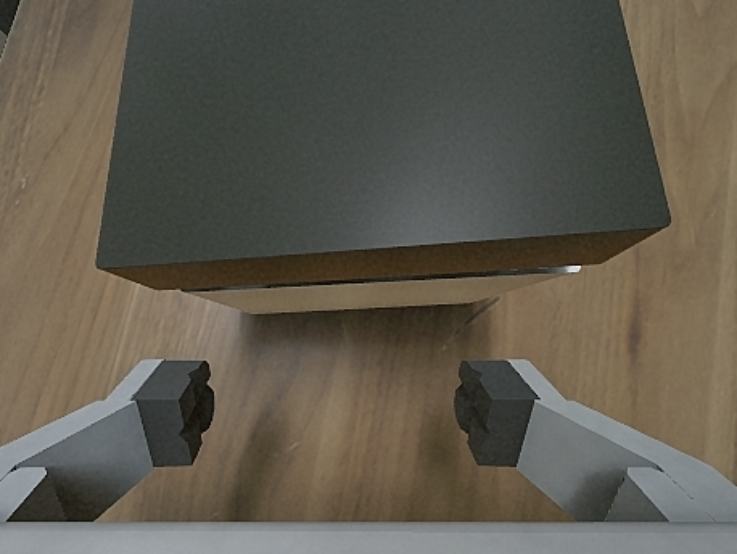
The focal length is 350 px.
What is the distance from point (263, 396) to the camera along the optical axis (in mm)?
162

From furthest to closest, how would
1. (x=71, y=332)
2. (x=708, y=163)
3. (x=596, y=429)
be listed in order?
(x=708, y=163) → (x=71, y=332) → (x=596, y=429)

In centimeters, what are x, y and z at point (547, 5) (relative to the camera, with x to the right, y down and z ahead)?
(3.6, -5.5, 8.2)

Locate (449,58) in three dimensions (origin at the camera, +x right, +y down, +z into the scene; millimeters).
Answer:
(16, -45, 80)

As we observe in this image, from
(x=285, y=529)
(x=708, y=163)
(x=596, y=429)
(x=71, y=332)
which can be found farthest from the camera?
(x=708, y=163)

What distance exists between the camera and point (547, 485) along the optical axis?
7.2 centimetres

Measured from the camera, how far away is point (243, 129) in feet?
0.262

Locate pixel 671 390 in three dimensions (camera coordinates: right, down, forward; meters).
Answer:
(0.141, 0.055, 0.181)

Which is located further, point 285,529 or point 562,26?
point 562,26

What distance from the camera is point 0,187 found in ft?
0.550

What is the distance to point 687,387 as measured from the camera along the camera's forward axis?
7.15 inches

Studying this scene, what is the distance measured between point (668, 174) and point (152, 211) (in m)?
0.237

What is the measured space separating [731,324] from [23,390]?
0.344 meters

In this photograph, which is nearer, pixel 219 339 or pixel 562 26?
pixel 562 26

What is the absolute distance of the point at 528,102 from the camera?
76 mm

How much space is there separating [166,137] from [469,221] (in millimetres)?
71

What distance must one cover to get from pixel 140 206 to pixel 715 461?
254 millimetres

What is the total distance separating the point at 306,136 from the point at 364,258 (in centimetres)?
3.0

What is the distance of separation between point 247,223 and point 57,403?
0.164 m

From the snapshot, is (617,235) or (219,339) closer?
(617,235)

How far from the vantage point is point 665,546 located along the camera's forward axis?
0.037 metres

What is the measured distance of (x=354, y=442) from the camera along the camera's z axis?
0.162m

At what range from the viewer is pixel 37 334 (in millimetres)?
156
